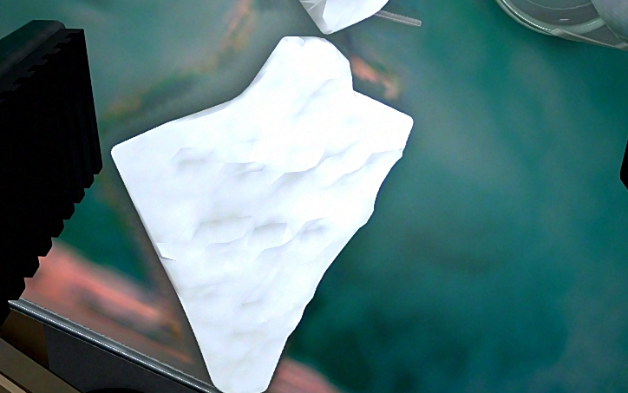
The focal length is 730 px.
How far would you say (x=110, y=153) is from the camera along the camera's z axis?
222 mm

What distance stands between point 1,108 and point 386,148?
0.178 metres

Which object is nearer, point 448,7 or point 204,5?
point 204,5

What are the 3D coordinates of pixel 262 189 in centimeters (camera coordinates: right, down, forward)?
(-1.6, -0.2, 22.8)

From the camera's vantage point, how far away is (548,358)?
1.042ft

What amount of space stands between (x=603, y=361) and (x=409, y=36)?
0.598 feet

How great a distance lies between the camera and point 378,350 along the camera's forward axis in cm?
28.2

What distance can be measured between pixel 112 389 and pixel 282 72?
3.016ft

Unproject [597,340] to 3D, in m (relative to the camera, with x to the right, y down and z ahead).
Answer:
(0.126, 0.064, 0.326)

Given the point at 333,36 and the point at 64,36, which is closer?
the point at 64,36

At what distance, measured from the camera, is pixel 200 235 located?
230mm

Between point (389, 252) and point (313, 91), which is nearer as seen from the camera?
point (313, 91)

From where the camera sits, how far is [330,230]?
0.246 meters

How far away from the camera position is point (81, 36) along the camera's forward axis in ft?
0.311

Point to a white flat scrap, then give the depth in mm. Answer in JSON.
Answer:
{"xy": [231, 252], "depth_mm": 235}

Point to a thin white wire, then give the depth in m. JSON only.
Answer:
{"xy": [396, 17], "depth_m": 0.242}

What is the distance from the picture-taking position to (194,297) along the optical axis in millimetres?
239

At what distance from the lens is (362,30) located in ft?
0.792

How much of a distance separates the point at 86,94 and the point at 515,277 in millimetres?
234
